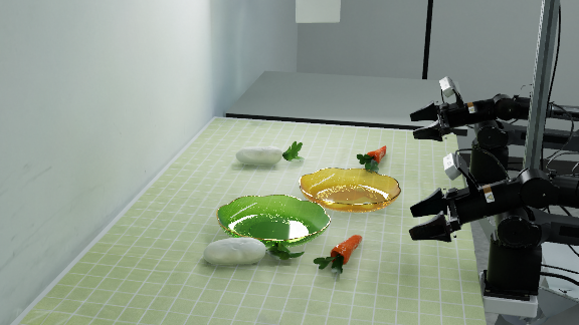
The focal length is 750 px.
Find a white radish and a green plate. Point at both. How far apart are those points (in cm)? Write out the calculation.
White radish: at (244, 157), depth: about 204.7 cm
Green plate: at (260, 225), depth: about 167.7 cm
Offset in the image plane: about 14.2 cm
Depth offset = 204.7 - 167.7 = 37.0 cm
Straight-line distance = sqrt(offset in the image plane^2 + depth offset^2) = sqrt(14.2^2 + 37.0^2) = 39.6 cm
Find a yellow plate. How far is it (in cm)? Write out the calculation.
Position in the image: (323, 182)
Opposite edges: (300, 188), (400, 192)
Span in pixels = sqrt((400 - 300)^2 + (192 - 188)^2) = 100 px
Physical span: about 24.2 cm
Distance from the camera = focal length * physical span / span in pixels = 750 * 24.2 / 100 = 181.5 cm
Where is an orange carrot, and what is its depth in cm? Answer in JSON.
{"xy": [345, 249], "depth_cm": 150.1}
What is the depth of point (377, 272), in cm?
147.7
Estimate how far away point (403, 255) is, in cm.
155.1
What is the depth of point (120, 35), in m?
1.690
